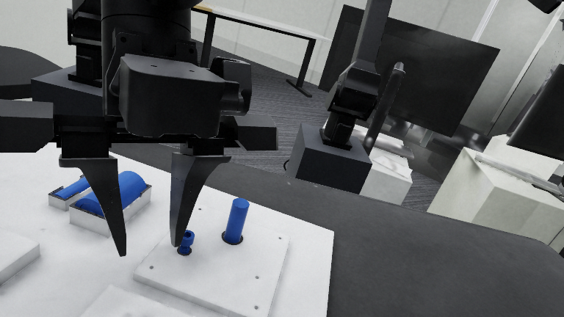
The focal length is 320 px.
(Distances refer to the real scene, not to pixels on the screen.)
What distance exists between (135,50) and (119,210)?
0.102 meters

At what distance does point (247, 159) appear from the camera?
2.133m

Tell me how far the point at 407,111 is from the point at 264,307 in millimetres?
1247

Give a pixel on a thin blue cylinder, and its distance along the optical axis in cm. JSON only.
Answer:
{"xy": [79, 184], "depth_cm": 31.4}

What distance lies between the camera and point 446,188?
72.29 inches

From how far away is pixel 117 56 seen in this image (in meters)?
0.185

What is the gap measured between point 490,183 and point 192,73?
157.2 cm

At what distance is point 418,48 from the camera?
125.4 cm

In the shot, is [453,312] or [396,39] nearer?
[453,312]

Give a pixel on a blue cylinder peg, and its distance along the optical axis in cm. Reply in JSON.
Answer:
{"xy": [236, 233], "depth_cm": 30.4}

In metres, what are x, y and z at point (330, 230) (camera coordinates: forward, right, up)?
(0.384, 0.058, -0.087)

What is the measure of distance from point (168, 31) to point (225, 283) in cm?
19.6

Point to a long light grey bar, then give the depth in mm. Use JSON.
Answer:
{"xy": [512, 171], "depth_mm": 1556}

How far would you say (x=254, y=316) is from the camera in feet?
0.800

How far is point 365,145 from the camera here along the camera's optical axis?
1221 mm

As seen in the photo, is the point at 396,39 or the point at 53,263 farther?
the point at 396,39

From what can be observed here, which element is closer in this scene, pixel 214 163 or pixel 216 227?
pixel 214 163

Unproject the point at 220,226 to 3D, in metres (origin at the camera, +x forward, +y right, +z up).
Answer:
(0.324, -0.062, -0.069)

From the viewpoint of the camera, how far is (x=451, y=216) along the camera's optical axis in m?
1.650

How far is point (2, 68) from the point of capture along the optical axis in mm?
1201
